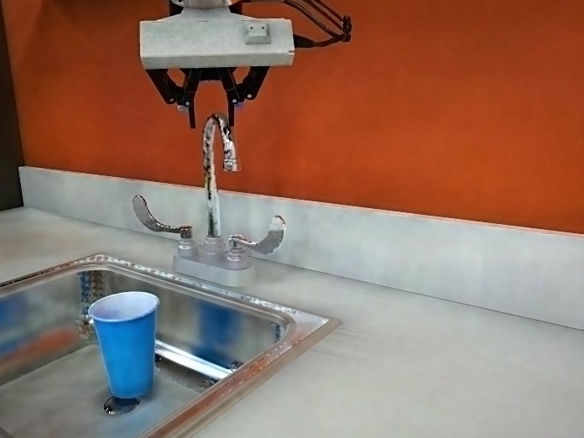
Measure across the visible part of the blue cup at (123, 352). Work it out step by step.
Actual size ≈ 13.7 cm
Edge pixels: (123, 292), (123, 398)
Size in pixels = 398 - 292 = 106 px
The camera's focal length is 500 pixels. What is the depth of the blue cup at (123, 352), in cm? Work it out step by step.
Depth = focal length * actual size / size in pixels = 500 * 13.7 / 106 = 64.6 cm
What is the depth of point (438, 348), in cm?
51.9
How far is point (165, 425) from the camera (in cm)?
40.7
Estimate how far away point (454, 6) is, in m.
0.576
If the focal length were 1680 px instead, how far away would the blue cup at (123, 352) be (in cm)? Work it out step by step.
Depth = focal length * actual size / size in pixels = 1680 * 13.7 / 106 = 217.1 cm
